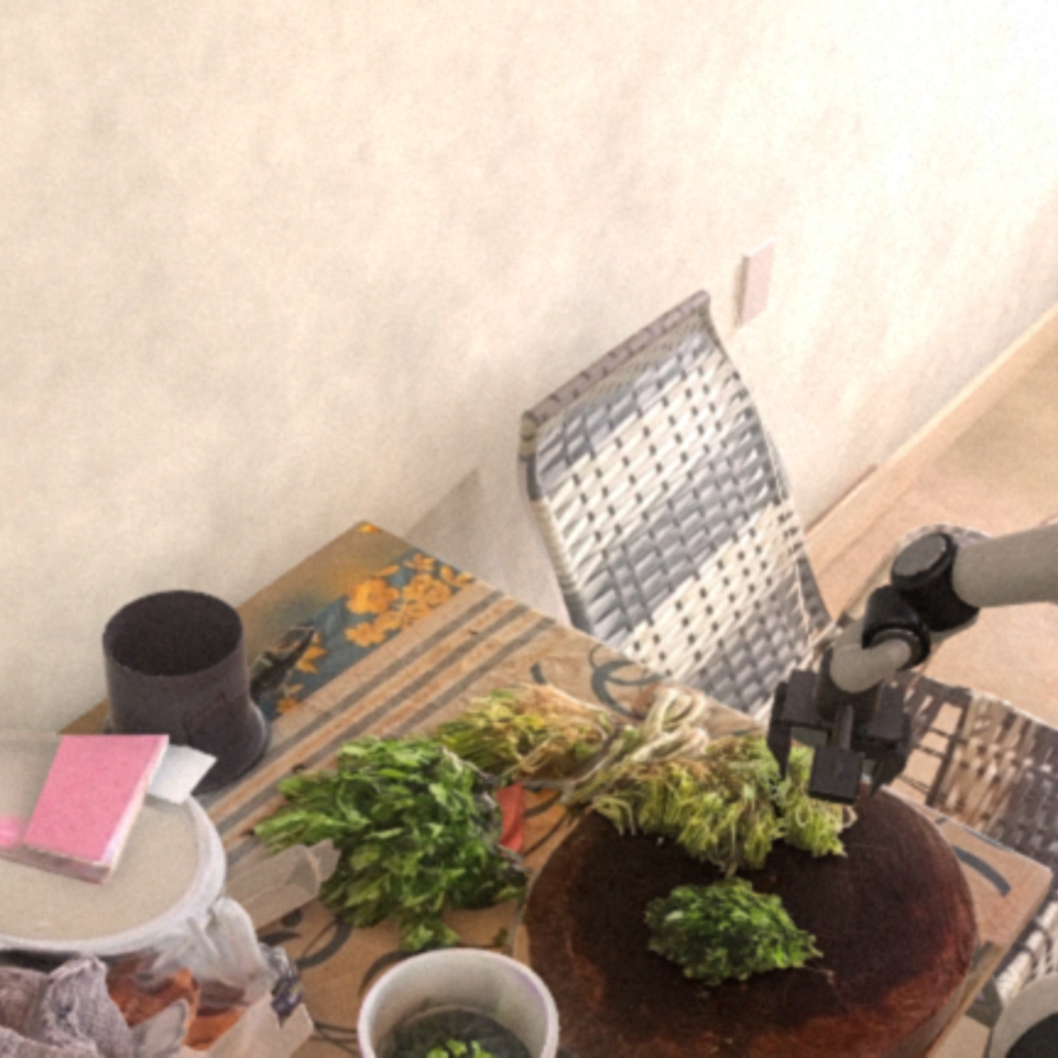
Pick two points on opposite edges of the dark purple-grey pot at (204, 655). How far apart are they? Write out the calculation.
Real size ≈ 12.6 cm
Opposite edges: (108, 690), (249, 690)
Size in the image = 249 - 108 = 141 px
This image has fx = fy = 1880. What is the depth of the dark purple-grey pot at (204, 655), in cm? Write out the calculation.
Depth = focal length · real size / size in the image = 1880 · 12.6 / 141 = 168.0 cm
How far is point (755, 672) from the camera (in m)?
2.541
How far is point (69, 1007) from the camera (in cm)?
140.2
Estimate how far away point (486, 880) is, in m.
1.645
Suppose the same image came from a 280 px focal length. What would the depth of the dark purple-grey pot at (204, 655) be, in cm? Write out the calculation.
Depth = focal length · real size / size in the image = 280 · 12.6 / 141 = 25.0 cm
